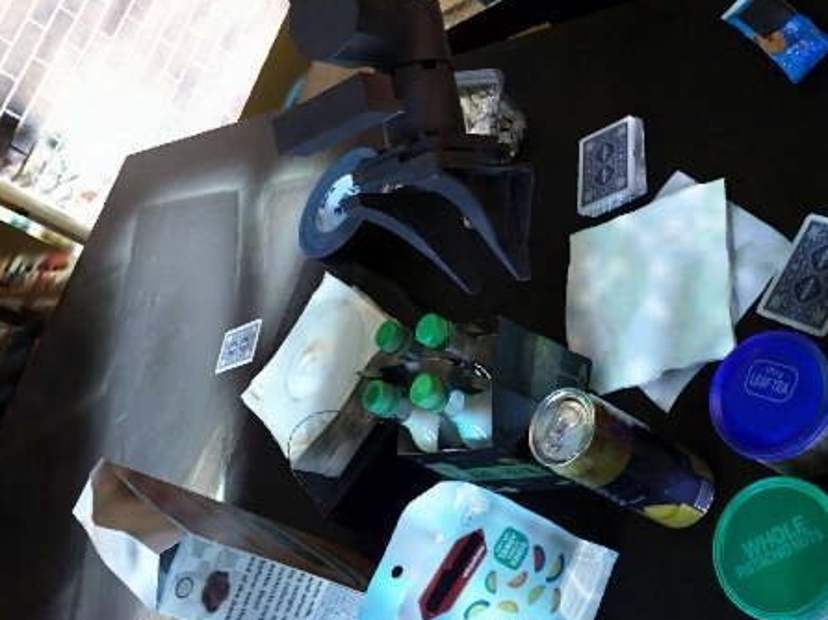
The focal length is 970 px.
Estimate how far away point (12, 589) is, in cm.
151.0
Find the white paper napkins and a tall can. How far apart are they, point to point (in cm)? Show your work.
White paper napkins: pixel (637, 271), depth ~ 84.3 cm
Tall can: pixel (663, 468), depth ~ 66.2 cm
Difference across the image ~ 13.1 cm
Depth difference = 84.3 - 66.2 = 18.1 cm
Total distance = sqrt(difference across the image**2 + depth difference**2) = sqrt(13.1**2 + 18.1**2) = 22.3 cm
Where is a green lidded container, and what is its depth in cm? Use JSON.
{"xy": [762, 572], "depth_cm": 58.4}
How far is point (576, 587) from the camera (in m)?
0.708
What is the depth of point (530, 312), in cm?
93.3
